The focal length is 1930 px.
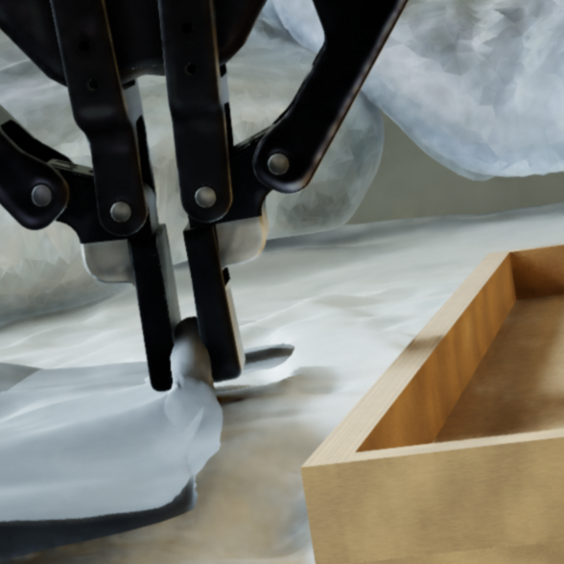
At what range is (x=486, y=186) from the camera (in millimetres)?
1670

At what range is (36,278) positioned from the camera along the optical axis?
1.183 meters

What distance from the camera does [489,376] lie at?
1.664 ft

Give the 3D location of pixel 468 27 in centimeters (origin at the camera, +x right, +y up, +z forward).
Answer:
(13.3, 18.2, 138.3)

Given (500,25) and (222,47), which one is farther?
(500,25)

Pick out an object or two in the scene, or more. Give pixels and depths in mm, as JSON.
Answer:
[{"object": "wooden tray wall", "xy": [430, 479], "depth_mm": 319}]

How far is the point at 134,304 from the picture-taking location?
1161 mm

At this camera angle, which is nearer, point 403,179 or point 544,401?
point 544,401

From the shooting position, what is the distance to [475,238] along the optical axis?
127.3cm

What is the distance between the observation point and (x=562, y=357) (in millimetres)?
521

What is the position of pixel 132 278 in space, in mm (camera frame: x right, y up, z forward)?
(-35, 1, 460)

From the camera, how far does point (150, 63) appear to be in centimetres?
44.9

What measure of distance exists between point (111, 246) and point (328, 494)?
0.152 m

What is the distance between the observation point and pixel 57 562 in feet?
1.304

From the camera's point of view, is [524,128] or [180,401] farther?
[524,128]

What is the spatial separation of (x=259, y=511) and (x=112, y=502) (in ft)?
0.288

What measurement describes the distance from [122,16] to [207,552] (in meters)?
0.126

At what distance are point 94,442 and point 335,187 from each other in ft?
3.213
